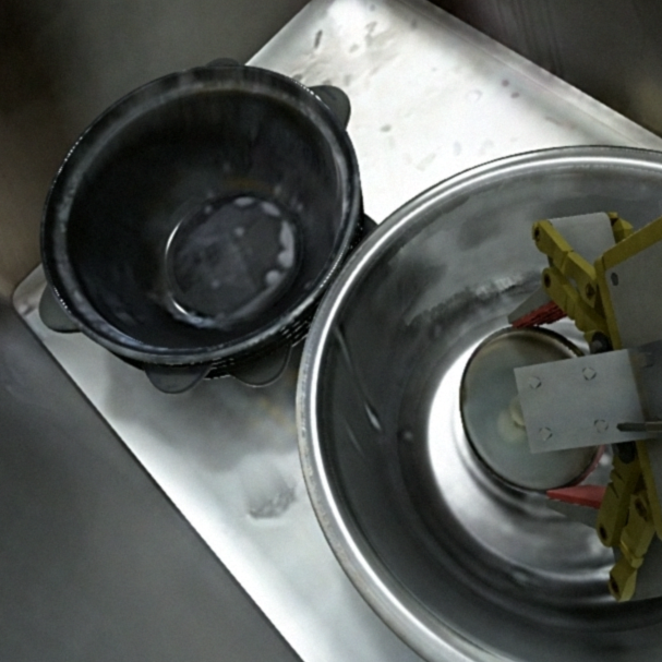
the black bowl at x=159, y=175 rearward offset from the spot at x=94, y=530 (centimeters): 13.8
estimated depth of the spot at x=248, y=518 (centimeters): 40.3
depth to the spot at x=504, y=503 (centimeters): 36.7
